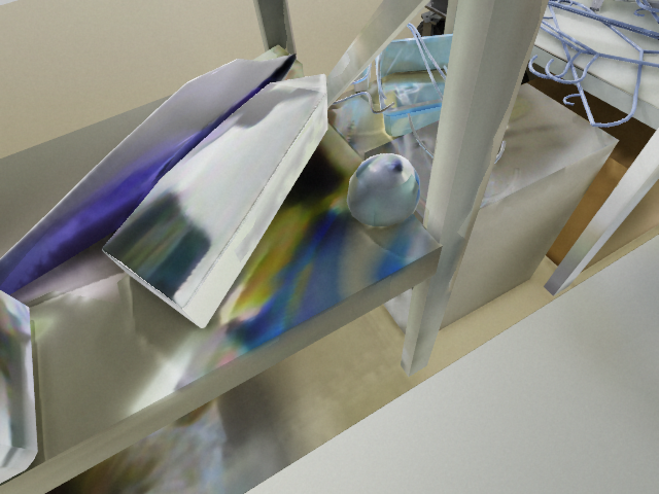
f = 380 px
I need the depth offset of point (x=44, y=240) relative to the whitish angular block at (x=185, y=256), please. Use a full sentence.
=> Along the optical axis, point (x=44, y=240) is offset behind the whitish angular block at (x=185, y=256) by 7.5 cm.
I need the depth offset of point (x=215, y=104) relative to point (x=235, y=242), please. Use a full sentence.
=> Along the optical axis, point (x=215, y=104) is offset behind point (x=235, y=242) by 14.3 cm.
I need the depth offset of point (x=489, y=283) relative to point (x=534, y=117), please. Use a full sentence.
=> Along the optical axis, point (x=489, y=283) is offset behind point (x=534, y=117) by 16.7 cm.
